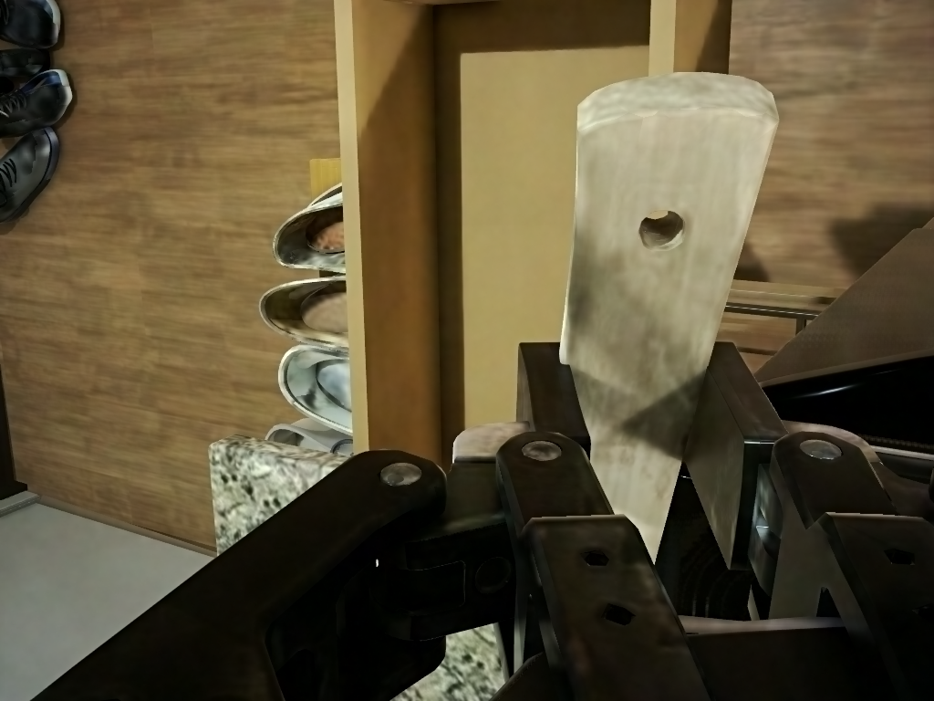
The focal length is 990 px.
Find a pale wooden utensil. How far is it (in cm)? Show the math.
Position in the image: (669, 301)
Endpoints: (567, 283), (719, 326)
Size in pixels = √((719 - 567)² + (326 - 283)²) = 158 px
Actual size ≈ 2.5 cm
Depth = focal length · actual size / size in pixels = 990 · 2.5 / 158 = 15.7 cm
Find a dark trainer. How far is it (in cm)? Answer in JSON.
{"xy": [15, 110], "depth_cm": 175.9}
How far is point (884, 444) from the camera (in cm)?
35.3
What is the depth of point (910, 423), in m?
0.371
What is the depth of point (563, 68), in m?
0.527
